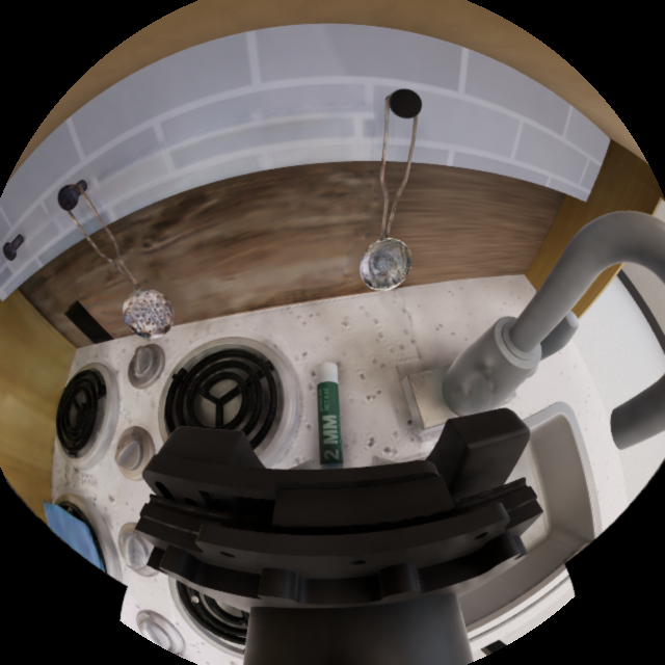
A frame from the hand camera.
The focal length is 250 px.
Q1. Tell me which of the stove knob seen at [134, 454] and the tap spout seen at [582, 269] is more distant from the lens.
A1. The stove knob

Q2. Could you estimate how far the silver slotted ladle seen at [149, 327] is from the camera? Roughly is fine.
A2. 17 centimetres

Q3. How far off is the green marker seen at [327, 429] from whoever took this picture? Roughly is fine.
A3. 16 centimetres

